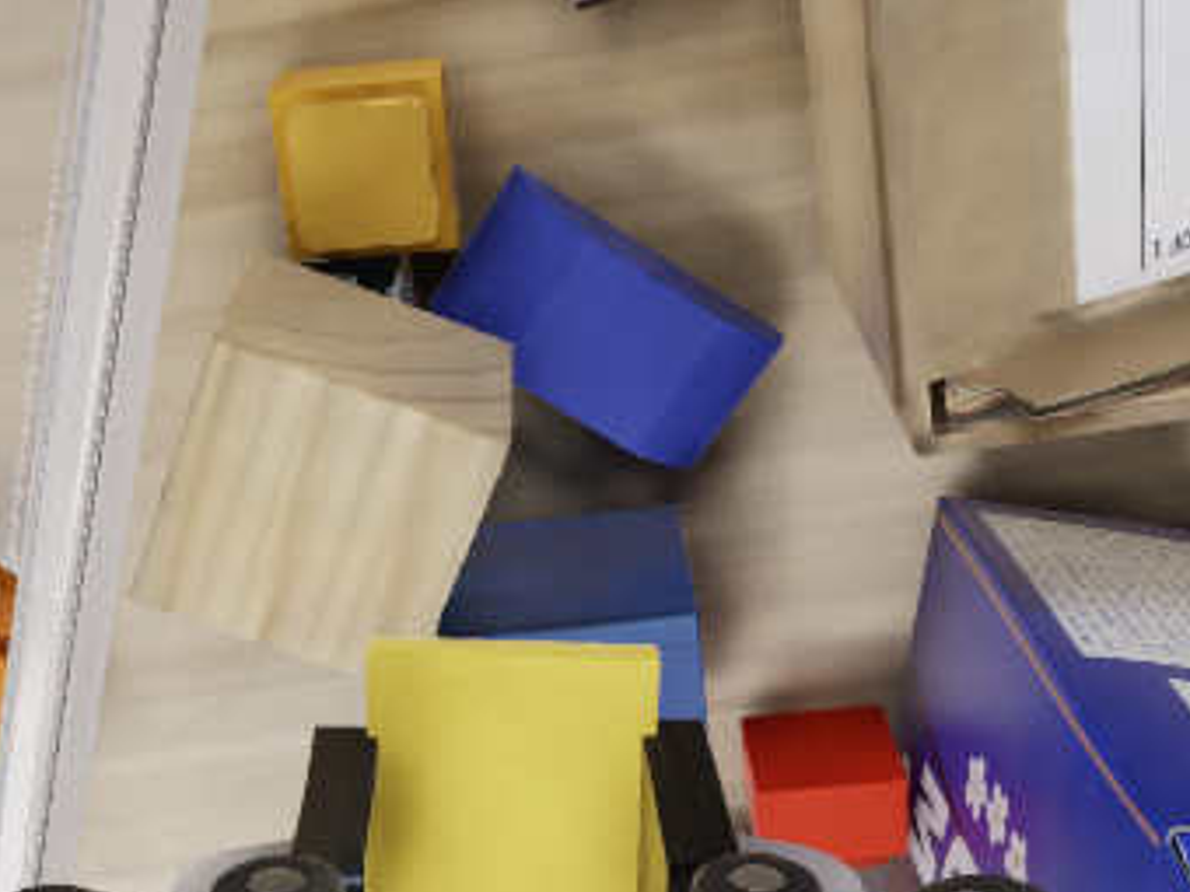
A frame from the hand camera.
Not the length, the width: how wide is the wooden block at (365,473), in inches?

2.0

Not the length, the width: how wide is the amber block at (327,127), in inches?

1.3

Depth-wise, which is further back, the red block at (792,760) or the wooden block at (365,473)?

red block

